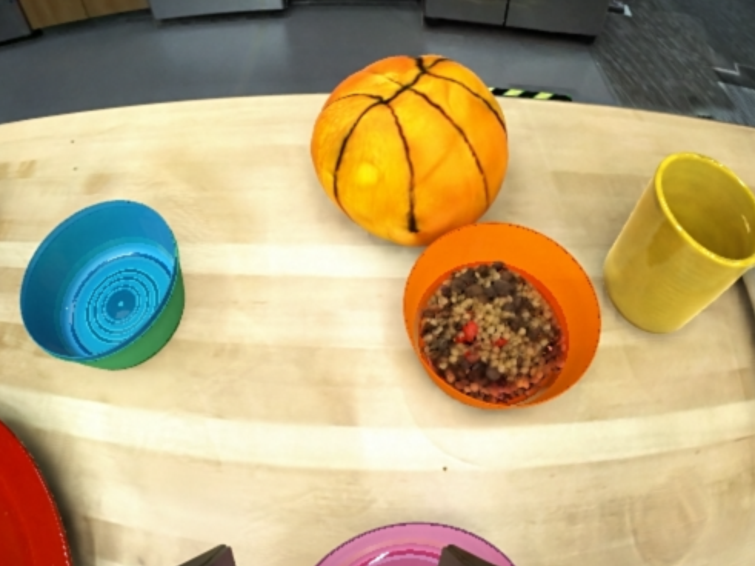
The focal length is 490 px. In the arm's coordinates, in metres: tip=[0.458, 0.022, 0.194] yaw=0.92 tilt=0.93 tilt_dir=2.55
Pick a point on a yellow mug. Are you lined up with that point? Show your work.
Yellow mug: pixel (671, 253)
Going straight down, the gripper lands at: (353, 546)
Offset right in the image ≈ 0.187 m
Offset up in the image ≈ 0.135 m
Image right, in the arm's axes = (cos(yaw), sin(yaw)) = (cos(0.92), sin(0.92)) = (0.606, 0.796)
Image up, in the arm's axes = (-sin(yaw), cos(yaw)) = (-0.796, 0.606)
Move = offset right * image right + offset up * image up = 0.187 * (0.606, 0.796) + 0.135 * (-0.796, 0.606) = (0.006, 0.231) m
New position = tip + move = (0.458, 0.022) + (0.006, 0.231) = (0.464, 0.253) m
Distance to move = sqrt(0.006^2 + 0.231^2) = 0.231 m
Lined up (within 0.02 m)? 0.231 >= 0.02, so no
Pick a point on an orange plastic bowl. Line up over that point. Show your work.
Orange plastic bowl: pixel (549, 277)
Going straight down, the gripper lands at: (353, 546)
Offset right in the image ≈ 0.132 m
Offset up in the image ≈ 0.157 m
Image right, in the arm's axes = (cos(yaw), sin(yaw)) = (cos(0.92), sin(0.92)) = (0.606, 0.796)
Image up, in the arm's axes = (-sin(yaw), cos(yaw)) = (-0.796, 0.606)
Move = offset right * image right + offset up * image up = 0.132 * (0.606, 0.796) + 0.157 * (-0.796, 0.606) = (-0.045, 0.200) m
New position = tip + move = (0.458, 0.022) + (-0.045, 0.200) = (0.413, 0.222) m
Distance to move = sqrt((-0.045)^2 + 0.200^2) = 0.205 m
Lined up before moving (within 0.02 m)? 0.205 >= 0.02, so no
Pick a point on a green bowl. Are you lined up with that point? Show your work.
Green bowl: pixel (123, 357)
Going straight down, the gripper lands at: (353, 546)
Offset right in the image ≈ -0.141 m
Offset up in the image ≈ 0.104 m
Image right, in the arm's axes = (cos(yaw), sin(yaw)) = (cos(0.92), sin(0.92)) = (0.606, 0.796)
Image up, in the arm's axes = (-sin(yaw), cos(yaw)) = (-0.796, 0.606)
Move = offset right * image right + offset up * image up = -0.141 * (0.606, 0.796) + 0.104 * (-0.796, 0.606) = (-0.168, -0.049) m
New position = tip + move = (0.458, 0.022) + (-0.168, -0.049) = (0.290, -0.027) m
Distance to move = sqrt((-0.168)^2 + (-0.049)^2) = 0.175 m
Lined up (within 0.02 m)? 0.175 >= 0.02, so no
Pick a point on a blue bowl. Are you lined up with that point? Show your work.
Blue bowl: pixel (97, 266)
Going straight down, the gripper lands at: (353, 546)
Offset right in the image ≈ -0.195 m
Offset up in the image ≈ 0.185 m
Image right, in the arm's axes = (cos(yaw), sin(yaw)) = (cos(0.92), sin(0.92)) = (0.606, 0.796)
Image up, in the arm's axes = (-sin(yaw), cos(yaw)) = (-0.796, 0.606)
Move = offset right * image right + offset up * image up = -0.195 * (0.606, 0.796) + 0.185 * (-0.796, 0.606) = (-0.265, -0.043) m
New position = tip + move = (0.458, 0.022) + (-0.265, -0.043) = (0.193, -0.021) m
Distance to move = sqrt((-0.265)^2 + (-0.043)^2) = 0.268 m
Lined up (within 0.02 m)? 0.268 >= 0.02, so no
